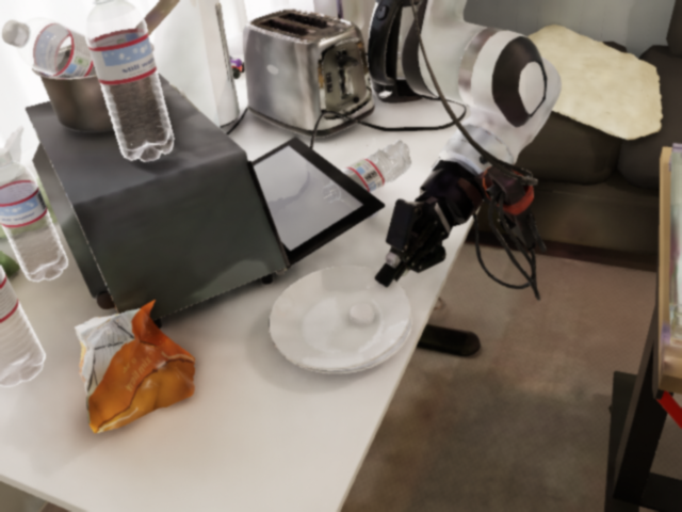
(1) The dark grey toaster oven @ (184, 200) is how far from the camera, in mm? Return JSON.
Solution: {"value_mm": 724}
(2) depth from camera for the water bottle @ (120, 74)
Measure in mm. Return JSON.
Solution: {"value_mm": 672}
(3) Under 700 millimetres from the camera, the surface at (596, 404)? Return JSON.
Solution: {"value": false}
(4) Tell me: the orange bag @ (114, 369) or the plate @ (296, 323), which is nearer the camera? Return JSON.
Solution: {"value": "orange bag"}
